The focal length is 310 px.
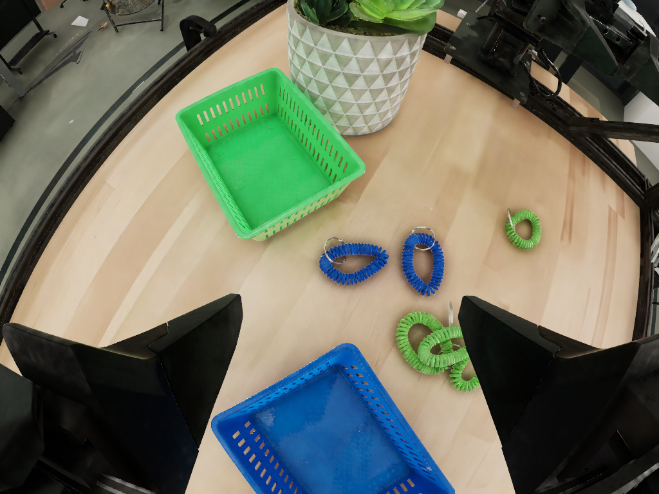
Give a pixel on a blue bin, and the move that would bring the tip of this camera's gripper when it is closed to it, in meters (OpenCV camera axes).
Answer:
(320, 446), offset (-0.016, 0.143, 0.109)

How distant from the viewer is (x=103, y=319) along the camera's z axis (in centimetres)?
23.9

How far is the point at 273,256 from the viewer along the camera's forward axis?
271 millimetres

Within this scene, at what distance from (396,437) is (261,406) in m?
0.11

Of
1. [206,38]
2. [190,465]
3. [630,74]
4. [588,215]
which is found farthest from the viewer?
[206,38]

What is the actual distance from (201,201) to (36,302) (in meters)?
0.24

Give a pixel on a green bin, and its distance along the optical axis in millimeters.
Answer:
(271, 185), 288 millimeters

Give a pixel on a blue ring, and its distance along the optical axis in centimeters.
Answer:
(437, 260), 26.9 centimeters

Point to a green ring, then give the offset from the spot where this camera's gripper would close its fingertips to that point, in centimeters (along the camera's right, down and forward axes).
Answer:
(515, 237), offset (18.7, -3.3, 17.4)

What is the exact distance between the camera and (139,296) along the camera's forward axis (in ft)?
0.82

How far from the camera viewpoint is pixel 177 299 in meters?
0.25

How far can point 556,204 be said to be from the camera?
1.030 ft

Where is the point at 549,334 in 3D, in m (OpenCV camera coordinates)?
(0.060, 0.024, 0.066)

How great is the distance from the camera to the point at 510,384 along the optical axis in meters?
0.07

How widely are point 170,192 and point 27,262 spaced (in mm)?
206

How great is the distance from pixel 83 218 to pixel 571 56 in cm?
182.0

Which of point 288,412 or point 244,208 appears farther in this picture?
point 244,208

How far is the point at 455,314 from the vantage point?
0.26 metres

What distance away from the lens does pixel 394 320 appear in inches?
10.23

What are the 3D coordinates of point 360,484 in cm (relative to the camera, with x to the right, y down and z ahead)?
(2.6, 20.5, 20.8)

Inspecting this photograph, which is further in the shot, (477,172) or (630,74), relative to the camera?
(477,172)
